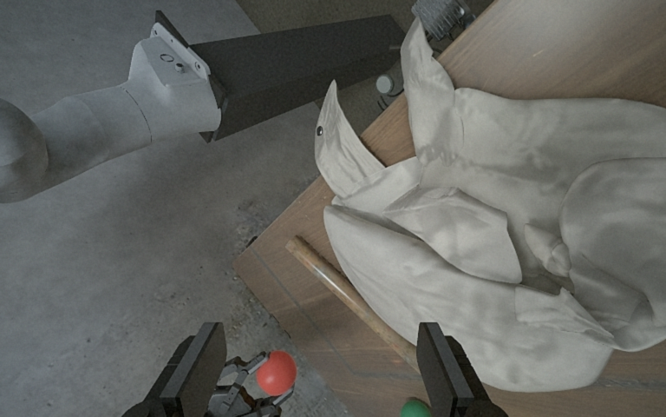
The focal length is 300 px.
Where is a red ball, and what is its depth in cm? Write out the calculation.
Pixel: (277, 379)
Opposite edges: (264, 363), (292, 384)
Size in pixels = sqrt((292 - 264)^2 + (384 - 363)^2) = 35 px
Physical size ≈ 5.4 cm
Depth = focal length * physical size / size in pixels = 300 * 5.4 / 35 = 46.3 cm
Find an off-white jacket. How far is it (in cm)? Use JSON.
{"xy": [580, 261], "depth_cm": 25.1}
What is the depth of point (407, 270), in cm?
38.0
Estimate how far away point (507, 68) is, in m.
0.293
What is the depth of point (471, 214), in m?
0.323
